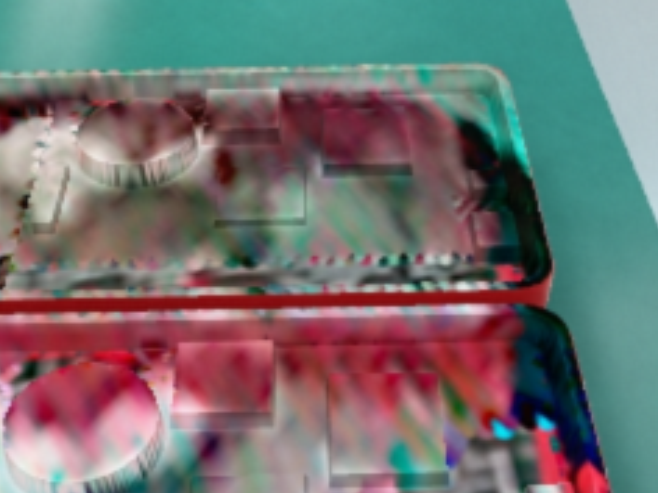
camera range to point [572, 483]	5 inches
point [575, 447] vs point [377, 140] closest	point [575, 447]
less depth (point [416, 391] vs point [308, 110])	point [416, 391]
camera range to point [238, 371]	6 inches
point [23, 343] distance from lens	6 inches
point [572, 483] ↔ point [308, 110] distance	4 inches
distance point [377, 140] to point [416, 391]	2 inches
